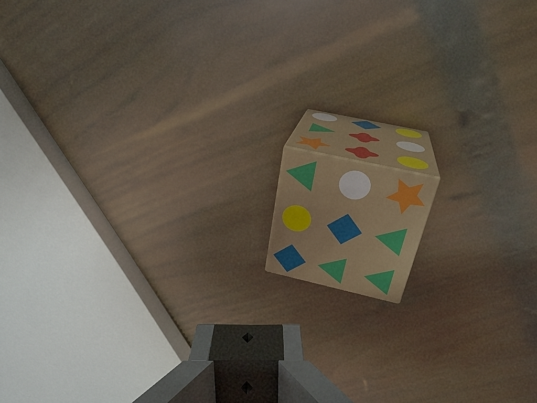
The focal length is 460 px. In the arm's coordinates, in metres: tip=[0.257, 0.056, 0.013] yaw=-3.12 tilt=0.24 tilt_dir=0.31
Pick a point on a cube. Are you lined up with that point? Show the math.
Cube: at (382, 186)
Spot straight below the gripper: (283, 252)
Offset right in the picture ≈ 0.034 m
Offset up in the picture ≈ 0.031 m
Picture right, in the arm's axes = (cos(yaw), sin(yaw)) = (cos(-3.12), sin(-3.12)) = (-1.000, -0.022)
Picture up, in the arm's axes = (-sin(yaw), cos(yaw)) = (0.022, -1.000)
Move = offset right * picture right + offset up * picture up = 0.034 * (-1.000, -0.022) + 0.031 * (0.022, -1.000) = (-0.033, -0.032) m
Target = tip + move = (0.257, 0.056) + (-0.033, -0.032) = (0.224, 0.024) m
Distance to move = sqrt((-0.033)^2 + (-0.032)^2) = 0.046 m
Lined up (within 0.02 m)? 0.046 >= 0.02, so no
